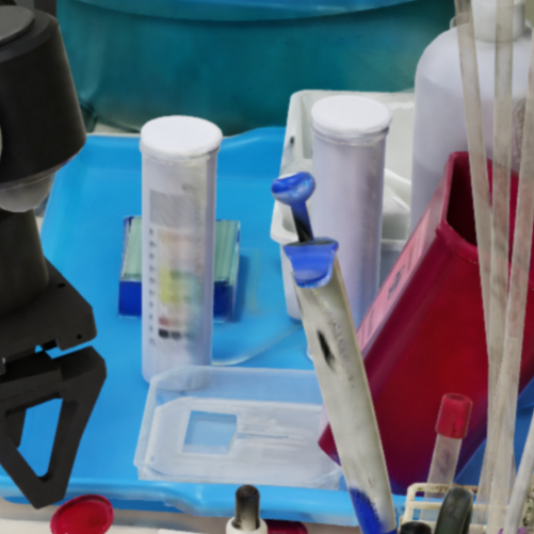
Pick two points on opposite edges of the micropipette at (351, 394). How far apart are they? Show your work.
Physical span: about 2.1 cm
Edge pixels: (324, 402), (369, 390)
Apparent span = sqrt((369 - 324)^2 + (402 - 390)^2) = 47 px
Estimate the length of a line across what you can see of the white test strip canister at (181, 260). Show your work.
Physical span: about 3.9 cm
Edge pixels: (142, 260), (214, 260)
Apparent span = 214 - 142 = 72 px
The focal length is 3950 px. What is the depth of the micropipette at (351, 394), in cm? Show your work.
Depth = focal length * physical span / apparent span = 3950 * 2.1 / 47 = 176.5 cm
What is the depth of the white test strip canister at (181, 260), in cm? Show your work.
Depth = focal length * physical span / apparent span = 3950 * 3.9 / 72 = 214.0 cm
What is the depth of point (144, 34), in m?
2.39
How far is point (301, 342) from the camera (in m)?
2.20
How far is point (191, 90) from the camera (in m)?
2.40
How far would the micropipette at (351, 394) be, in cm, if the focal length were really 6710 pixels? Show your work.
Depth = focal length * physical span / apparent span = 6710 * 2.1 / 47 = 299.8 cm
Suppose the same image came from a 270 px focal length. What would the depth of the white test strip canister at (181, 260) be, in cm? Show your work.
Depth = focal length * physical span / apparent span = 270 * 3.9 / 72 = 14.6 cm
